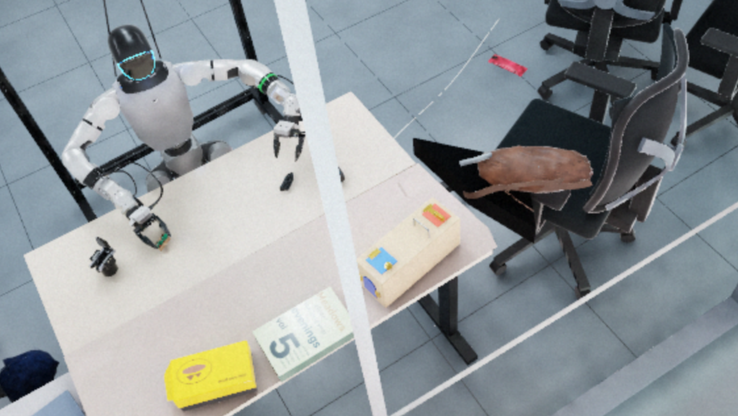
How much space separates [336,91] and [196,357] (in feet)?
6.75

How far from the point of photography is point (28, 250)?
3.36 metres

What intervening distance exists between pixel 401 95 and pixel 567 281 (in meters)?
1.29

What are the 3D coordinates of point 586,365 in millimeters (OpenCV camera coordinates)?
(822, 595, 2797)

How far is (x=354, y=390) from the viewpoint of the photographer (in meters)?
2.83

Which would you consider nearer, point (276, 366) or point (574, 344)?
point (276, 366)

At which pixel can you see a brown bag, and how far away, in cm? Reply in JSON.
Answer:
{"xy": [565, 186], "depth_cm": 224.8}

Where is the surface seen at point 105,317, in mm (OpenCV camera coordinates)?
(-755, 315, 2188)

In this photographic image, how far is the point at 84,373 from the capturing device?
2.09 m

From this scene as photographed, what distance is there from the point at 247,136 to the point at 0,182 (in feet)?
3.87

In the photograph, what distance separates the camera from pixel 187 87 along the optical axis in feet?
12.78

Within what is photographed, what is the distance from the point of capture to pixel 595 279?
3006mm

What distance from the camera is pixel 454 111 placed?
362.7 centimetres

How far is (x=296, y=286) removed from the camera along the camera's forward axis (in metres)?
2.19

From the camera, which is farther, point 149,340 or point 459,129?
point 459,129

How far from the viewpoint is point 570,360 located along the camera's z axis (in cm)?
281.6

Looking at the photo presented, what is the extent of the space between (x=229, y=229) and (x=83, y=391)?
1.996 feet

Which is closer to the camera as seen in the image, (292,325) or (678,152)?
(292,325)

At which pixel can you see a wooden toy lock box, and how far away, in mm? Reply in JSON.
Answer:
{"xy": [422, 245], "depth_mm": 2073}
